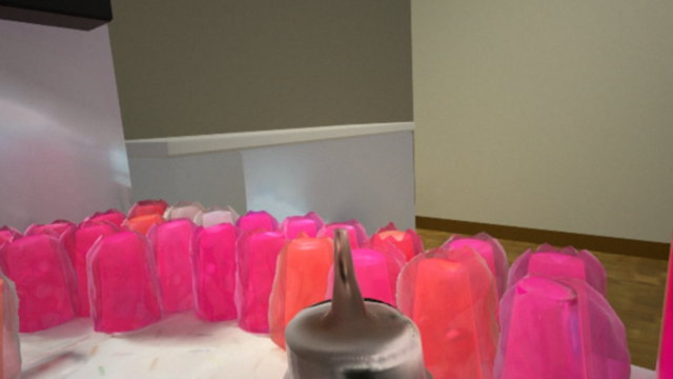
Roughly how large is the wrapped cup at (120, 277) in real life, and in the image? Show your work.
Physical size: about 13.0 cm
Edges: (113, 234), (130, 331)
Size in pixels = sqrt((130 - 113)^2 + (331 - 234)^2) = 98 px
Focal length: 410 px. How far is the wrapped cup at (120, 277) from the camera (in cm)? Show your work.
Distance = focal length * physical size / size in pixels = 410 * 13.0 / 98 = 54.4 cm
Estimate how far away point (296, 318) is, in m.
0.128
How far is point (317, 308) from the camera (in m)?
0.134
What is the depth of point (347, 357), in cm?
10.4
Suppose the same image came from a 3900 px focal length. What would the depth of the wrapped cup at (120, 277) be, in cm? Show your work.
Distance = focal length * physical size / size in pixels = 3900 * 13.0 / 98 = 517.3 cm
